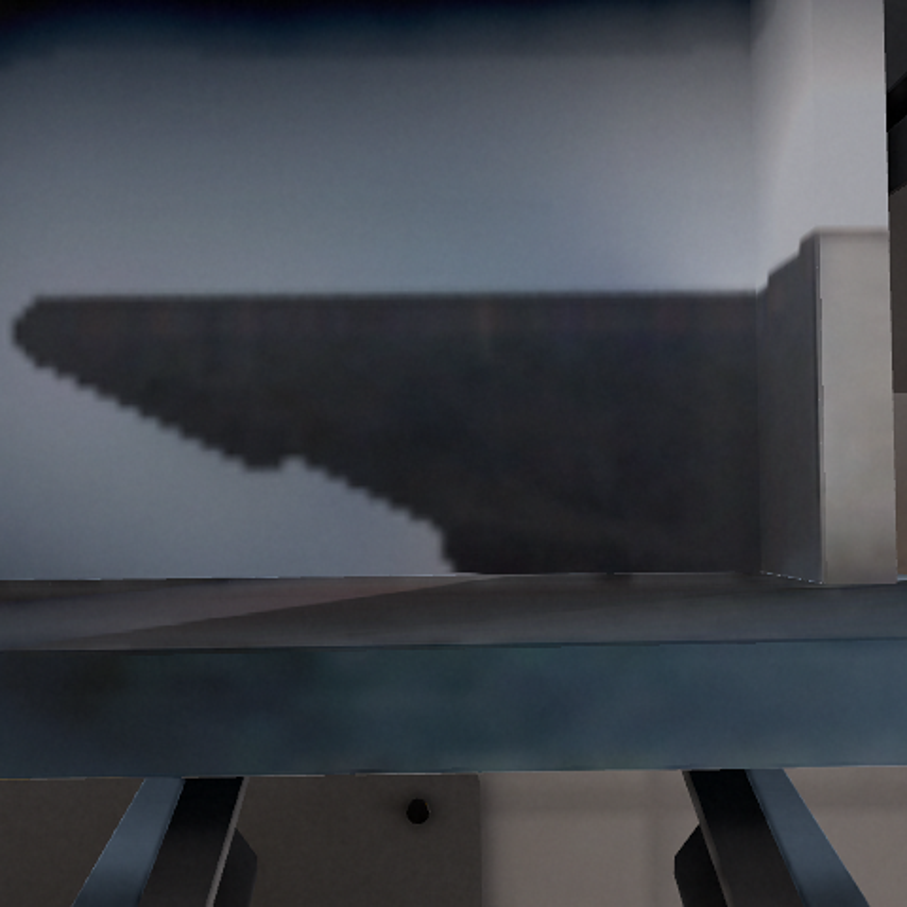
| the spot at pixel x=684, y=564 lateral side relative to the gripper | Right |
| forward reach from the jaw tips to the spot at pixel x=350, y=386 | 145mm |
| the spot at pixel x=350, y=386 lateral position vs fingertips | 26mm left |
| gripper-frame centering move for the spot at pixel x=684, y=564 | 54mm right, then 12mm down |
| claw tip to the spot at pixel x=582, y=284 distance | 164mm |
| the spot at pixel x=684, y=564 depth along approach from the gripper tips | 133mm |
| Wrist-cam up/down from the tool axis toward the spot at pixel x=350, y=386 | Up |
